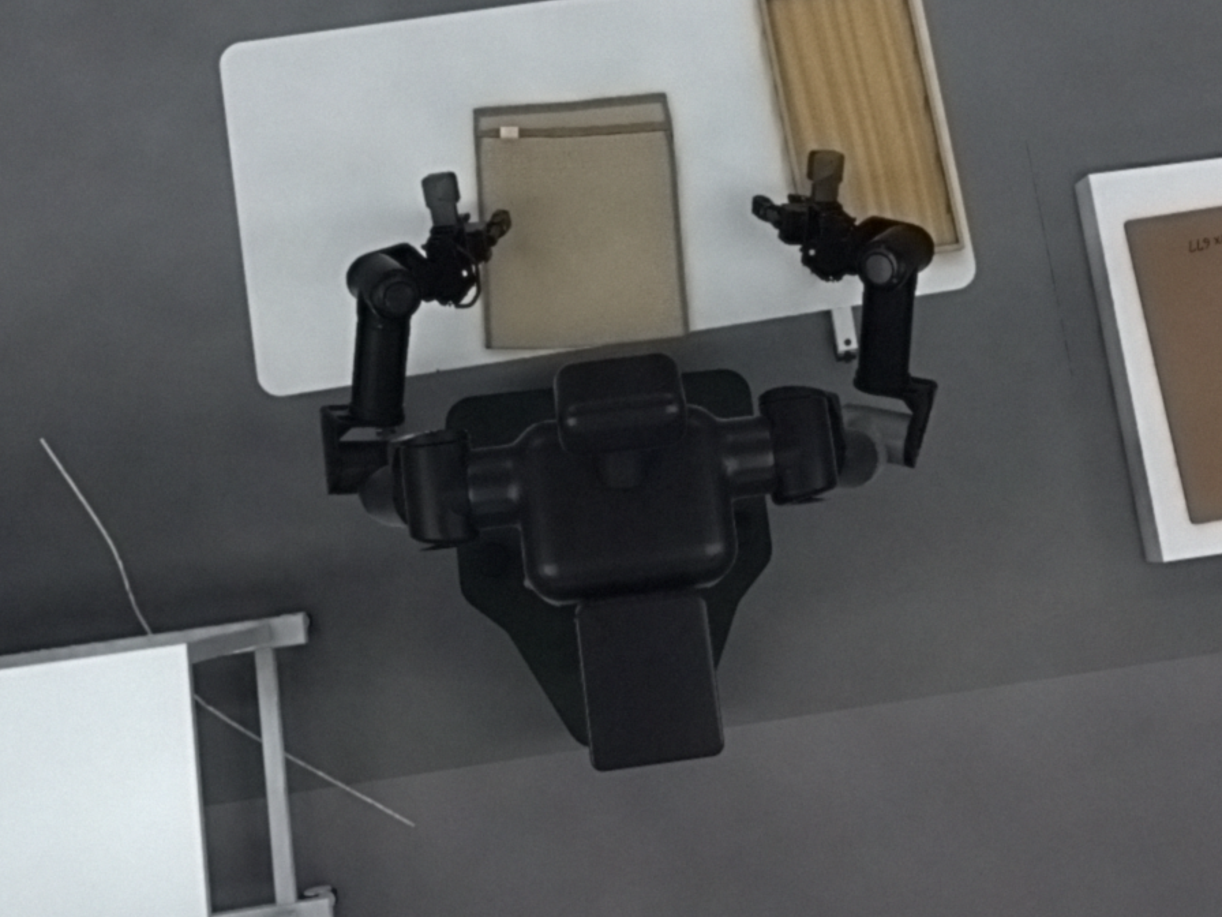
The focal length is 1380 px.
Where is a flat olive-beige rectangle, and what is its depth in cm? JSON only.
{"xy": [583, 277], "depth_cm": 226.3}
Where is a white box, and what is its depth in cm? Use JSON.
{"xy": [1140, 393], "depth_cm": 299.9}
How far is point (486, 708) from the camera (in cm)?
290.3
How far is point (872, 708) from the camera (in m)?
2.946
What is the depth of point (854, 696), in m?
2.948
